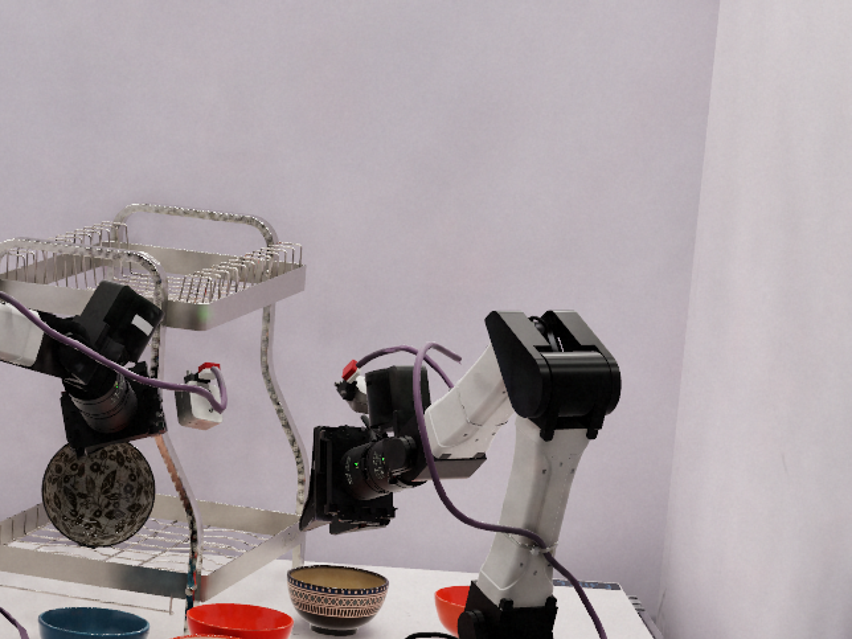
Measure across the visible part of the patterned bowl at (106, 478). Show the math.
Physical size ≈ 11.7 cm
Edges: (42, 496), (154, 493)
Apparent size = √((154 - 42)² + (496 - 493)²) = 112 px
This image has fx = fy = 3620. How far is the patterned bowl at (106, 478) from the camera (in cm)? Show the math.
Depth = focal length · physical size / apparent size = 3620 · 11.7 / 112 = 378.2 cm
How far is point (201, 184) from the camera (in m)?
4.294
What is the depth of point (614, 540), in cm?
442.9
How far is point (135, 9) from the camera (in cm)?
424.5
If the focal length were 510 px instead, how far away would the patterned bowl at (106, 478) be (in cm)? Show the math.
Depth = focal length · physical size / apparent size = 510 · 11.7 / 112 = 53.3 cm
